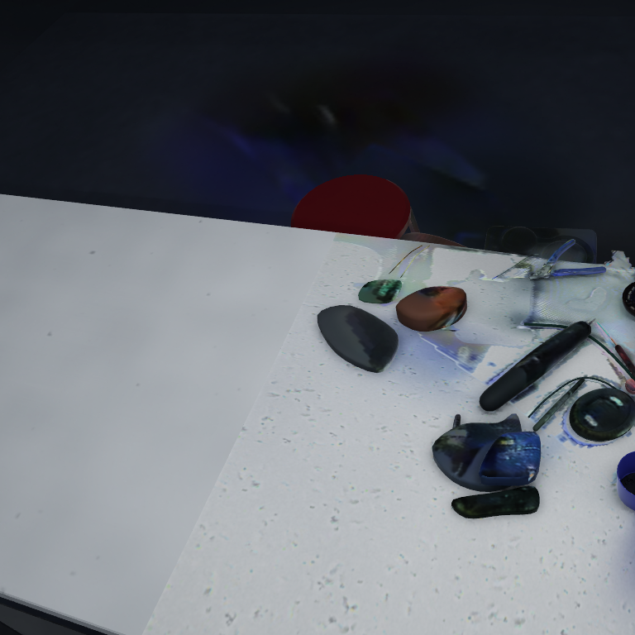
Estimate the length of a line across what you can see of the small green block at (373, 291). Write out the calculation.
Actual size ≈ 6.6 cm
Edges: (359, 291), (399, 291)
Apparent size = 399 - 359 = 40 px
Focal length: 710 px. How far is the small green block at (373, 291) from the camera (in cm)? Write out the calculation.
Depth = focal length × actual size / apparent size = 710 × 6.6 / 40 = 117.2 cm
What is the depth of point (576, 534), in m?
0.856
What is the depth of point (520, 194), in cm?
236.5
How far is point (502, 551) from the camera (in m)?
0.857
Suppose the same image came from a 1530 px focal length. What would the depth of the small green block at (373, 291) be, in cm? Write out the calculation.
Depth = focal length × actual size / apparent size = 1530 × 6.6 / 40 = 252.4 cm
